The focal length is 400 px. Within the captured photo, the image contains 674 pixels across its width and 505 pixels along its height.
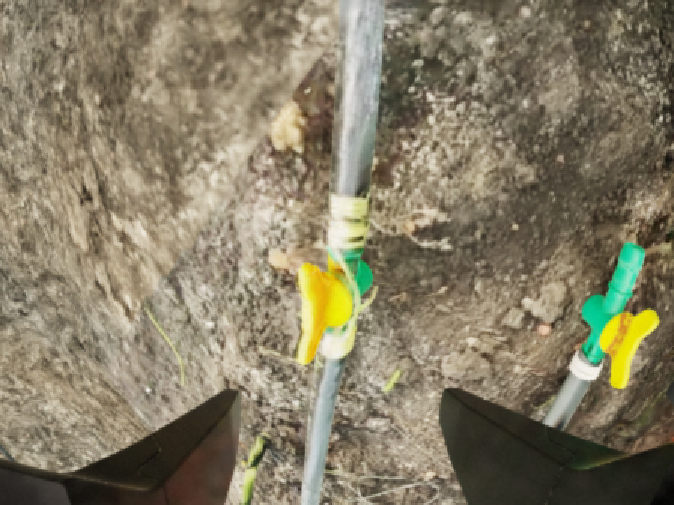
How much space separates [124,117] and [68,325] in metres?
0.563

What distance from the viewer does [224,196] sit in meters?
0.261

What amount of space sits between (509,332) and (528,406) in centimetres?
10.1

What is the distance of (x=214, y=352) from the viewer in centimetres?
38.0

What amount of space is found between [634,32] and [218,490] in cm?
29.9

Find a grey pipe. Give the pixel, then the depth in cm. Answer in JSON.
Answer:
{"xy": [555, 418], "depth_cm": 23.7}

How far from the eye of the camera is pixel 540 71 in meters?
0.184

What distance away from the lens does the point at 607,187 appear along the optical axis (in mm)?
208

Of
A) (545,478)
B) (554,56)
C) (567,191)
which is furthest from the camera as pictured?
(567,191)

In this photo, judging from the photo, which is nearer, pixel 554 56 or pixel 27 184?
pixel 554 56

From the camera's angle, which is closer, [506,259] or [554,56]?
[554,56]

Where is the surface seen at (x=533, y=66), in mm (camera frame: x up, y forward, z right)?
(100, 185, 107)

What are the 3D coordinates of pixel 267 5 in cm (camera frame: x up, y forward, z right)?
(15.3, 21.4, -3.9)

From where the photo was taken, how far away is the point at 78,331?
0.647 m

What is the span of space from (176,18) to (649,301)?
0.390 meters

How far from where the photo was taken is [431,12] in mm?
176

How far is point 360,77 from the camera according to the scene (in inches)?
5.75

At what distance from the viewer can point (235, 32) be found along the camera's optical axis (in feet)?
0.751
